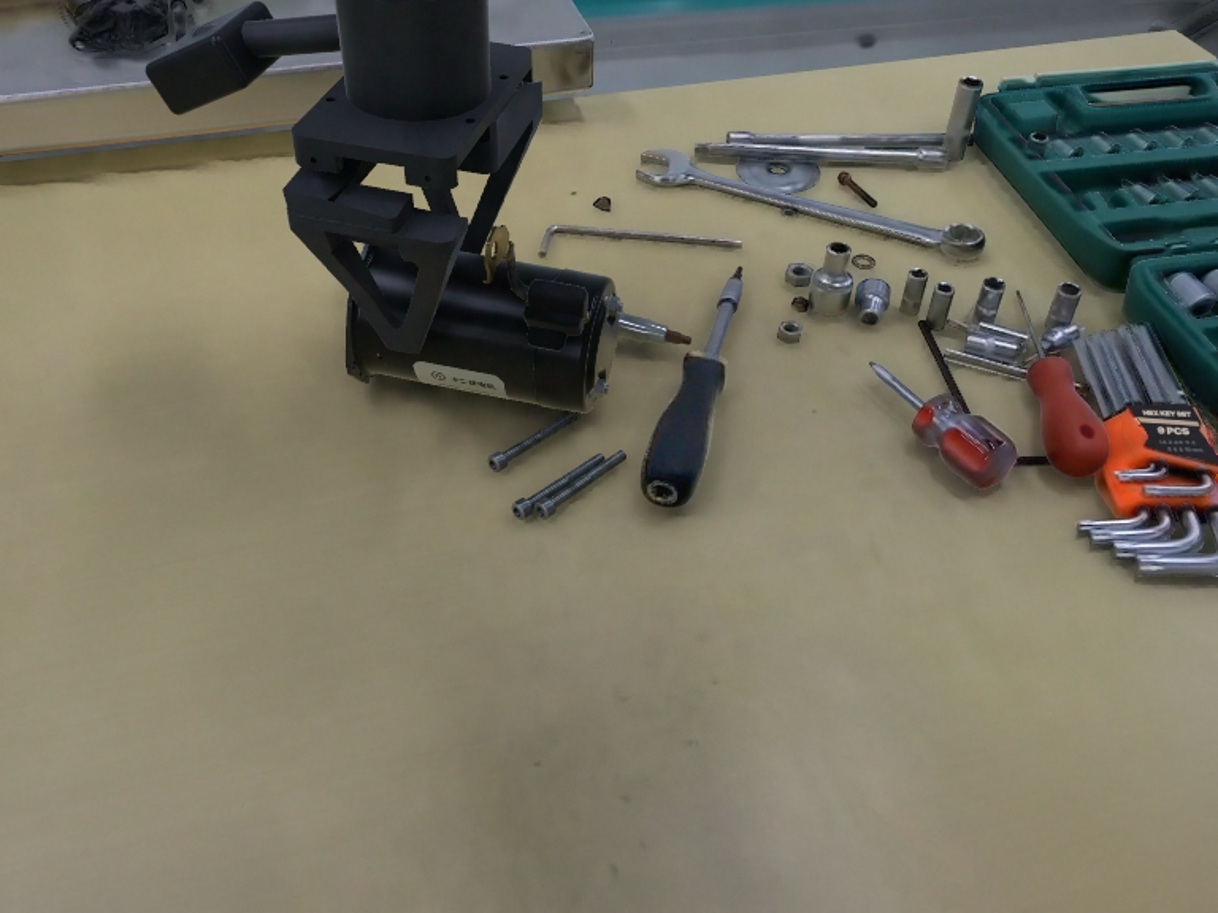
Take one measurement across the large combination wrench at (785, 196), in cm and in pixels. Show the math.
Physical span ~ 18.7 cm
Edges: (667, 169), (984, 244)
Span in the image = sqrt((984 - 667)**2 + (244 - 169)**2) = 326 px
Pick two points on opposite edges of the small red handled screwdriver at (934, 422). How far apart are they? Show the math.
Physical span ~ 2.5 cm
Edges: (920, 441), (954, 397)
Span in the image = sqrt((954 - 920)**2 + (441 - 397)**2) = 56 px
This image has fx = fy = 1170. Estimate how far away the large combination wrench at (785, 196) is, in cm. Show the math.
Distance from the camera = focal length * physical span / span in the image = 1170 * 18.7 / 326 = 67.1 cm
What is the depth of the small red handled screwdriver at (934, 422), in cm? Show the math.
Distance from the camera = focal length * physical span / span in the image = 1170 * 2.5 / 56 = 52.2 cm
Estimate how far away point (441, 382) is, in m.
0.536
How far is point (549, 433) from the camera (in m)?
0.532
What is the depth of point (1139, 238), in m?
0.643
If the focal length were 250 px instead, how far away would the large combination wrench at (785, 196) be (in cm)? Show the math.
Distance from the camera = focal length * physical span / span in the image = 250 * 18.7 / 326 = 14.3 cm
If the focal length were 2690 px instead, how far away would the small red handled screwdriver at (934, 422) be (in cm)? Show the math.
Distance from the camera = focal length * physical span / span in the image = 2690 * 2.5 / 56 = 120.1 cm
